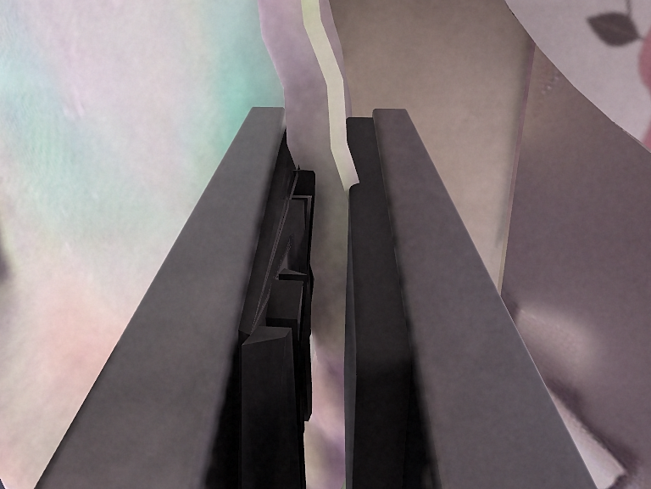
[INFO] the spot at pixel (x=202, y=306) depth (from camera): 4 cm.
[INFO] the spot at pixel (x=325, y=439) depth (from camera): 8 cm.
[INFO] the spot at pixel (x=4, y=463) depth (from camera): 16 cm.
[INFO] the spot at pixel (x=233, y=29) depth (from camera): 11 cm.
[INFO] the spot at pixel (x=72, y=247) depth (from camera): 17 cm.
[INFO] the spot at pixel (x=375, y=115) depth (from camera): 8 cm.
[INFO] estimated depth of the spot at pixel (x=452, y=8): 21 cm.
